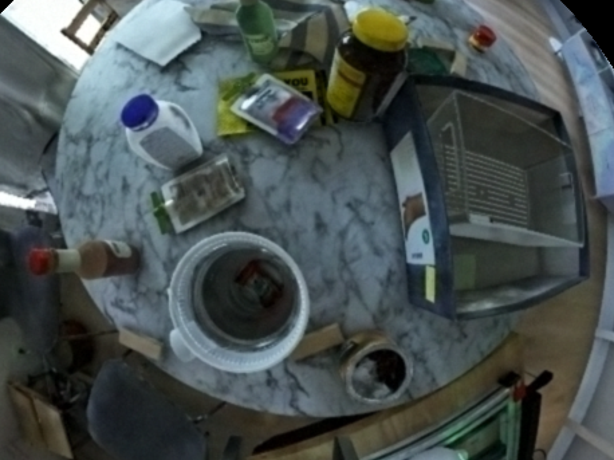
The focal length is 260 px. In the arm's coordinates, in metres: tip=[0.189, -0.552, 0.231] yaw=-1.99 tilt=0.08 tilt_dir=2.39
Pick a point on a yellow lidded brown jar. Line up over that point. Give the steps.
Yellow lidded brown jar: at (349, 89)
Spot straight below the gripper: (292, 324)
Error right in the picture ≈ 0.065 m
Error up in the picture ≈ 0.284 m
Picture right, in the arm's axes = (cos(yaw), sin(yaw)) = (cos(-1.99), sin(-1.99)) = (-0.407, -0.913)
Picture up, in the arm's axes = (-sin(yaw), cos(yaw)) = (0.913, -0.407)
Move = error right * picture right + error up * picture up = 0.065 * (-0.407, -0.913) + 0.284 * (0.913, -0.407) = (0.233, -0.175) m
Goal = tip + move = (0.189, -0.552) + (0.233, -0.175) = (0.422, -0.727) m
Length of the move = sqrt(0.233^2 + (-0.175)^2) = 0.291 m
Lined up before moving (within 0.02 m)? 0.291 >= 0.02, so no
